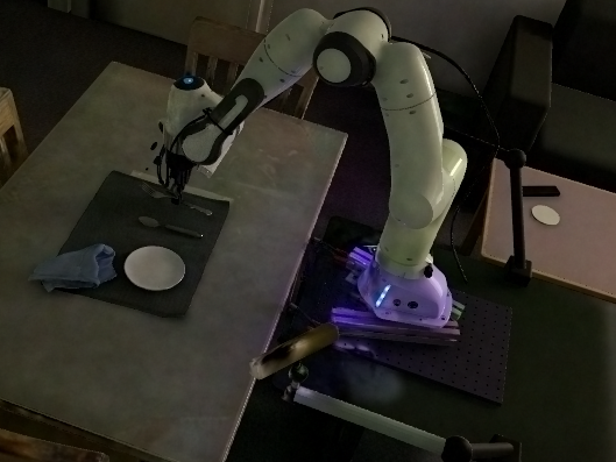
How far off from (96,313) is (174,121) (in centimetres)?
46.5

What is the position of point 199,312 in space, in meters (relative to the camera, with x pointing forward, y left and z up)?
(1.847, 0.245, -0.184)

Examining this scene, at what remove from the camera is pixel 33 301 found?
5.809 ft

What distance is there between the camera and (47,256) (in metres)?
1.873

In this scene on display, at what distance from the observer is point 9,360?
65.03 inches

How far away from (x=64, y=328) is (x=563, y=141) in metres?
2.201

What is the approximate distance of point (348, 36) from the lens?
153.0 cm

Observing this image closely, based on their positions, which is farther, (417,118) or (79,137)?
(79,137)

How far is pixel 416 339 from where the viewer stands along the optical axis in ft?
6.307

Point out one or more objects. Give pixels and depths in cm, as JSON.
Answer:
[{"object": "white plate", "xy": [151, 268], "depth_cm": 190.5}, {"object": "blue cloth napkin", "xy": [54, 270], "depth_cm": 180.0}]

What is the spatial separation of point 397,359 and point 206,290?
46.5cm

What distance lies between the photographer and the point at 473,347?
196.0 cm

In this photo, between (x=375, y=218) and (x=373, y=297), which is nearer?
(x=373, y=297)

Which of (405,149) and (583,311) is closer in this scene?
(405,149)

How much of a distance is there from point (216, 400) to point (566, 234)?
1.593 meters

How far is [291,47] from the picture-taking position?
1.615 meters

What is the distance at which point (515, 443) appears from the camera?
175.6 cm

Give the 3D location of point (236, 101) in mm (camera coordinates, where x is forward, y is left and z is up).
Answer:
(1685, 147, 266)
